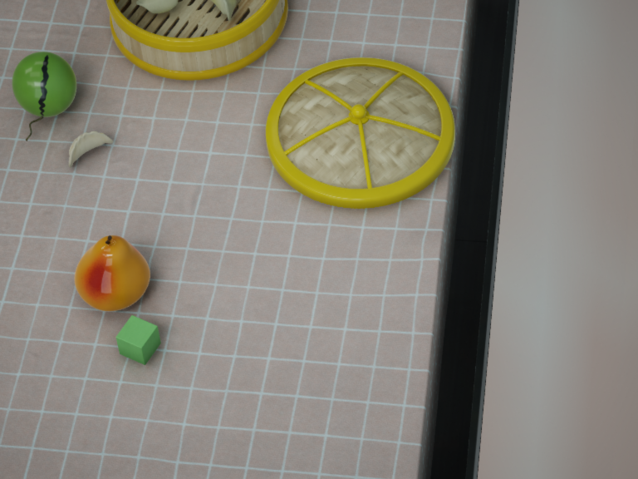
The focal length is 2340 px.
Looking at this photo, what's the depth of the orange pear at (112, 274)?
I'd estimate 2.55 meters.
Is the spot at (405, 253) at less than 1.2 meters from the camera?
no
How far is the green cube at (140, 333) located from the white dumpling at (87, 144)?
Straight line: 0.30 meters.
